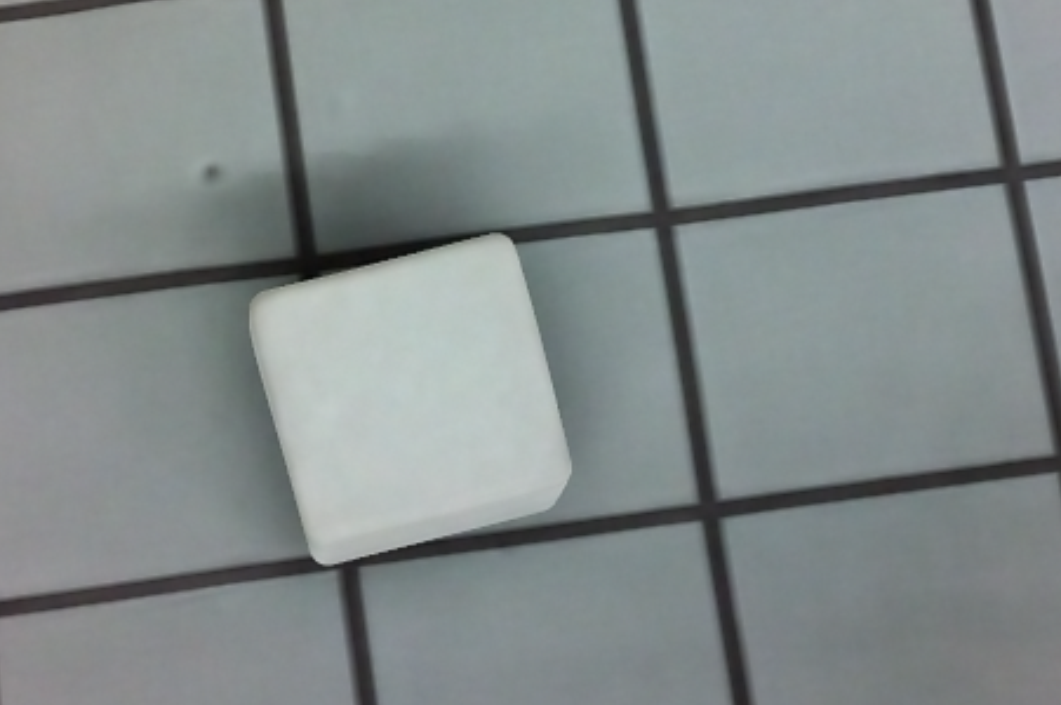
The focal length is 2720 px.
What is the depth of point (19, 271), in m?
0.354
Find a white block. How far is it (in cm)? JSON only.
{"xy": [356, 356], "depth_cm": 32.6}
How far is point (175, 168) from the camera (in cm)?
35.8
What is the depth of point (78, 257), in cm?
35.5
